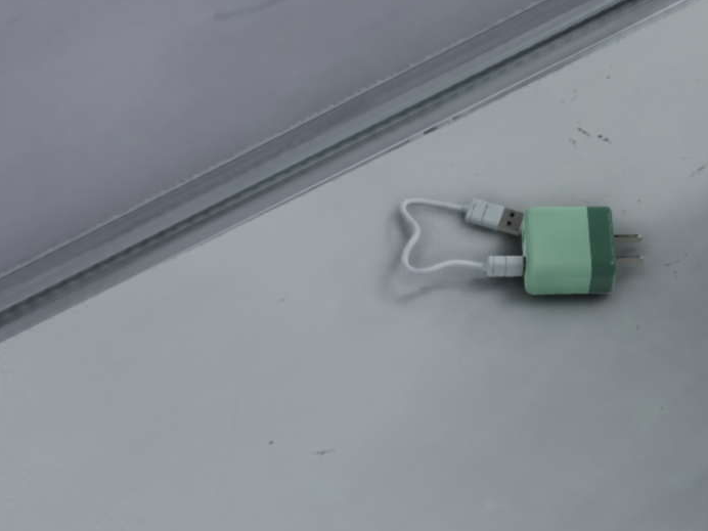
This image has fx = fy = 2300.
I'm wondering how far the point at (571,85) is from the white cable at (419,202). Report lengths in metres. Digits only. 0.113
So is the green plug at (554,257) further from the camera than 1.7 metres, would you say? no
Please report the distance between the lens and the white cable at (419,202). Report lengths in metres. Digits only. 1.219
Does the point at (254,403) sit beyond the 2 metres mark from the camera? no
